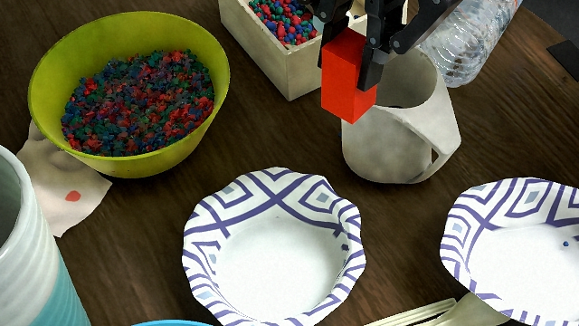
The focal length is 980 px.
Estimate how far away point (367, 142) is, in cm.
80.1
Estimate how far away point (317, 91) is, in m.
0.919
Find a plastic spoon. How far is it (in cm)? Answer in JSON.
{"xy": [444, 306], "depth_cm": 76.0}
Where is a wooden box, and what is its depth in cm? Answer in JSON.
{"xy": [281, 60], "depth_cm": 87.7}
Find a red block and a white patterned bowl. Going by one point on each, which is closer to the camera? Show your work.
Red block: at (337, 83), depth ≈ 69.2 cm
White patterned bowl: at (273, 277), depth ≈ 78.8 cm
Depths: 69.2 < 78.8
Closer to the camera: red block
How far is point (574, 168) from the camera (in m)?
0.846
